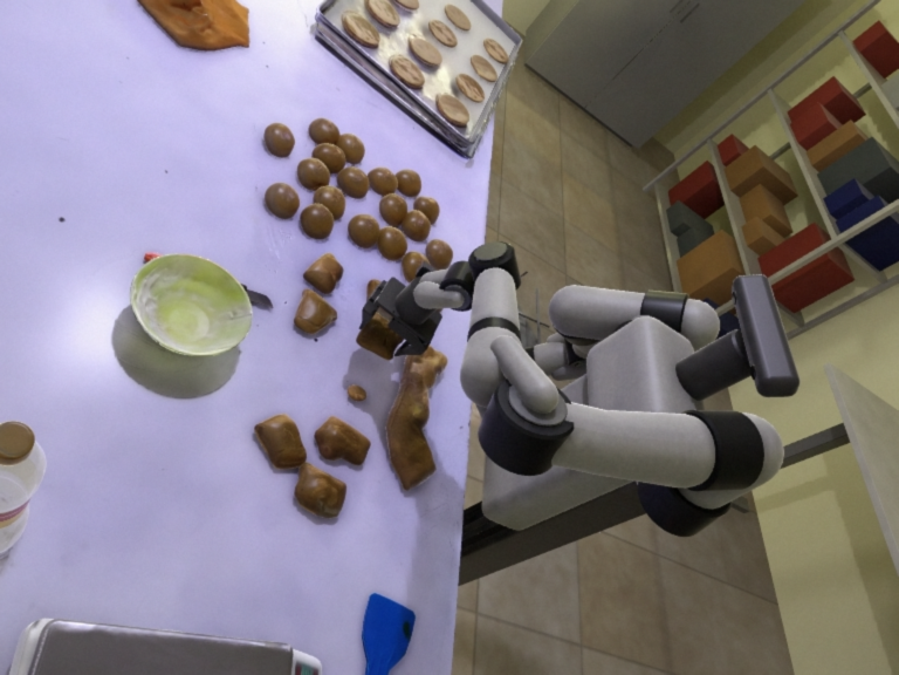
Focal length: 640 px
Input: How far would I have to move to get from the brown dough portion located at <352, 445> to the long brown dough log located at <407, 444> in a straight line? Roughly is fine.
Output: 9 cm.
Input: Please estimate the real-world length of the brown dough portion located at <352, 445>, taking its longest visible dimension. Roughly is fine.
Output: 8 cm.
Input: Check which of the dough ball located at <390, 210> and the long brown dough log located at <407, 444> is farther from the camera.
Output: The dough ball.
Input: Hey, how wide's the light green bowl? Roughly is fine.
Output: 16 cm.
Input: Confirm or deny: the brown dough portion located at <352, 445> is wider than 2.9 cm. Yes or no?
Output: Yes.
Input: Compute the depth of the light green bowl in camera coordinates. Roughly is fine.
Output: 93 cm.
